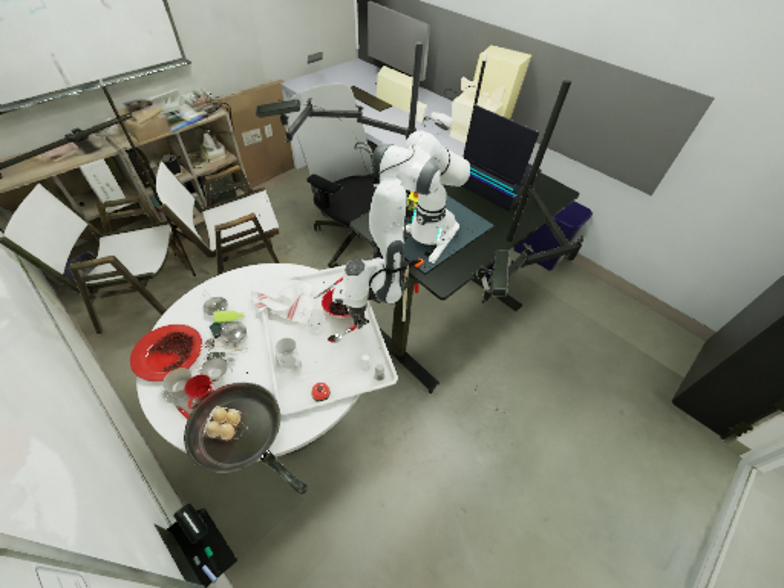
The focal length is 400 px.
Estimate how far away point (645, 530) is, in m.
1.888
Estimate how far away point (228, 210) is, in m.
2.665
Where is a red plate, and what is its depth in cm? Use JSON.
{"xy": [149, 368], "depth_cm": 152.3}
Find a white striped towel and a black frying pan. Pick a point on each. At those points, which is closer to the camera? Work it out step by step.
White striped towel: at (268, 291), depth ~ 170.5 cm
Black frying pan: at (253, 405), depth ~ 144.5 cm
Comparison: 144.5 < 170.5
Answer: black frying pan
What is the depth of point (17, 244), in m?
1.948
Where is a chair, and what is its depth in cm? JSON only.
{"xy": [242, 225], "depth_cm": 260.5}
